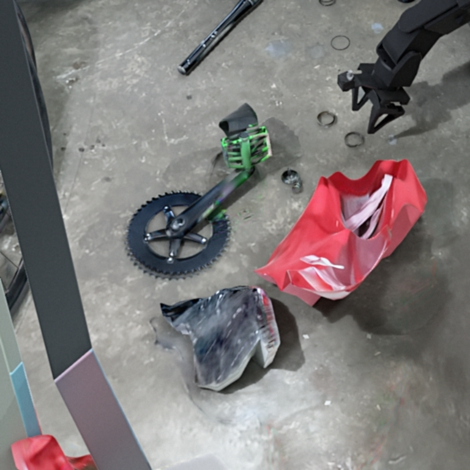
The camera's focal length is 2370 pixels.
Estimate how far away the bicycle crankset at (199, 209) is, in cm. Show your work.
True size ≈ 33.1 cm
Endpoints: (145, 267), (268, 138)
Size in pixels = √((268 − 145)² + (267 − 138)²) = 178 px
Depth = focal length × true size / size in pixels = 2370 × 33.1 / 178 = 440.7 cm
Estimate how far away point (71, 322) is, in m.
3.621
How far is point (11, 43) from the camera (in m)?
3.110
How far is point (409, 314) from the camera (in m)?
4.235
